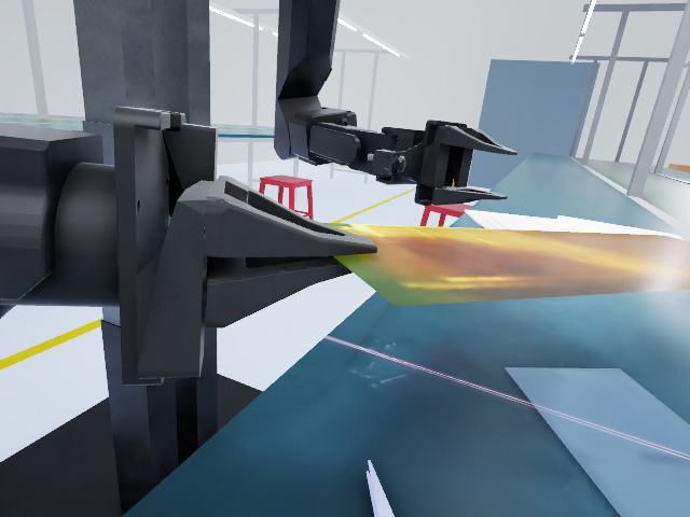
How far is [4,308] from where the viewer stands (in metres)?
0.154

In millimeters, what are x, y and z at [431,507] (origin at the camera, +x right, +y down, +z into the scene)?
(38, 110, 179)

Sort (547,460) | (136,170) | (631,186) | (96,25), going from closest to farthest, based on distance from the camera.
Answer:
(136,170) < (547,460) < (96,25) < (631,186)

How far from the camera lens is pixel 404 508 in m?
0.177

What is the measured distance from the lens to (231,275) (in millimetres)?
154

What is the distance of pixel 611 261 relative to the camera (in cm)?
23.9

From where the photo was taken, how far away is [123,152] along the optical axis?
127 mm

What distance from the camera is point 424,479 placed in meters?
0.193

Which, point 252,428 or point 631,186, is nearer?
point 252,428

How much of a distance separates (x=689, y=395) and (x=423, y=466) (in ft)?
0.710

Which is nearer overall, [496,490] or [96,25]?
[496,490]

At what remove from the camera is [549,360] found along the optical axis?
0.310 metres

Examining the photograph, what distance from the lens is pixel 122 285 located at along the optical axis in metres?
0.140

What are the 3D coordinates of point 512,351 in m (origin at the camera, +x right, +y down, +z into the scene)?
(0.131, 0.073, 0.317)

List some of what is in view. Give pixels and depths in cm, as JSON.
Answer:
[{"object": "pointed strip", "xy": [381, 499], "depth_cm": 17.0}]

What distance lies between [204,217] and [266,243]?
0.025 meters

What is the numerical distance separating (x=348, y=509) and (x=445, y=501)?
45mm

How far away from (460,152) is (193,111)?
0.353 meters
